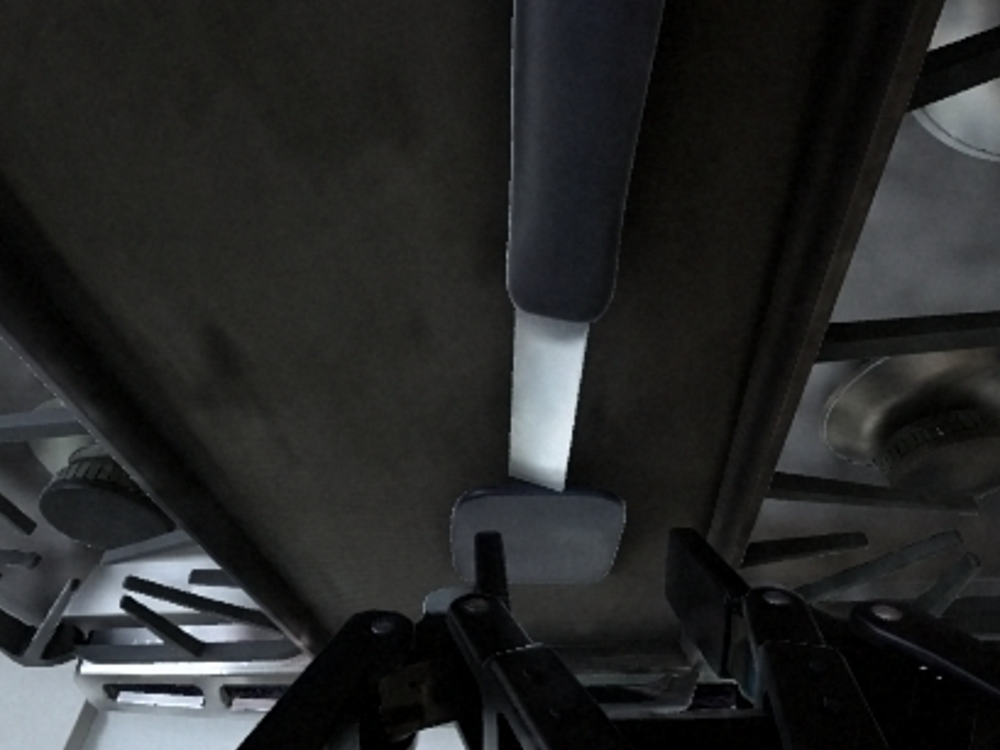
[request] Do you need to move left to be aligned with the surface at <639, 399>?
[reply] no
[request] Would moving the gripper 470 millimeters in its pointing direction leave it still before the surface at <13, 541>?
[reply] no
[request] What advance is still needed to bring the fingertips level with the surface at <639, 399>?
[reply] 1.4 inches
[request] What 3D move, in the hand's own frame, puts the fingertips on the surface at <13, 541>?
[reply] left: 14.1 inches, then down: 4.1 inches, then forward: 9.7 inches
